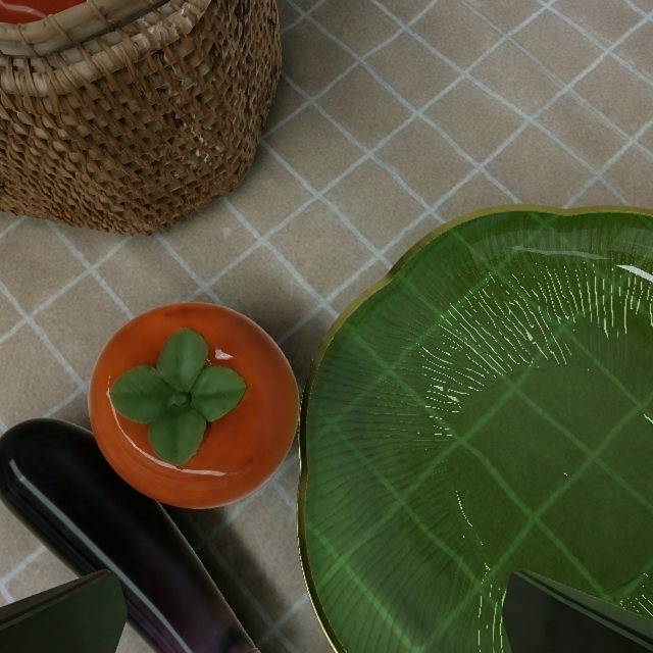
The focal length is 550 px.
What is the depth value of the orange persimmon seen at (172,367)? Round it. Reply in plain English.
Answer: It's roughly 8 inches from the lens.
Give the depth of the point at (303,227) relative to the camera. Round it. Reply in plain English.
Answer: 12 inches or so.
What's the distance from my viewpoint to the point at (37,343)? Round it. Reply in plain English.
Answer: The camera is 11 inches from the point at (37,343).
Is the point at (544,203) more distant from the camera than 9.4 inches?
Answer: Yes
